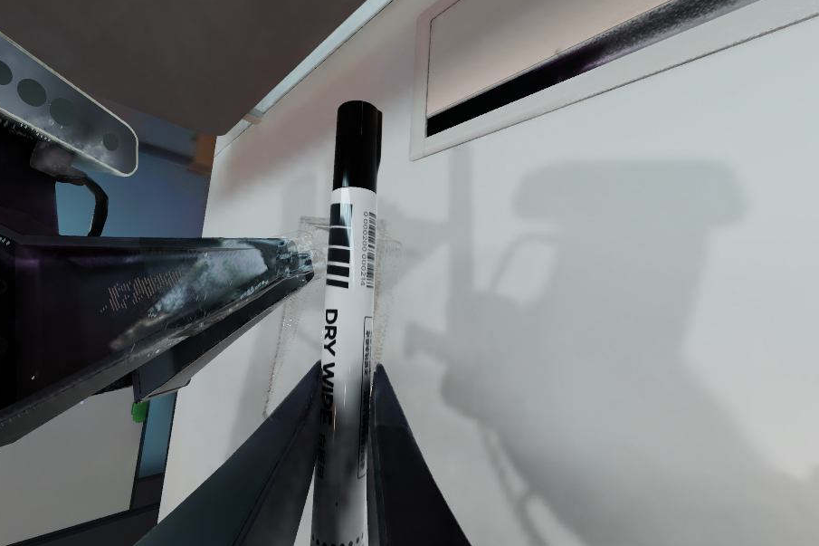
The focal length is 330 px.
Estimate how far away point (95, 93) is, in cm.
42.3
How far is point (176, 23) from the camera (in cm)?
30.6
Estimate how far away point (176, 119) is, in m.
0.474
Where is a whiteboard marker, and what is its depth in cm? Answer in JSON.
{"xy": [354, 308], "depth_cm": 9.8}
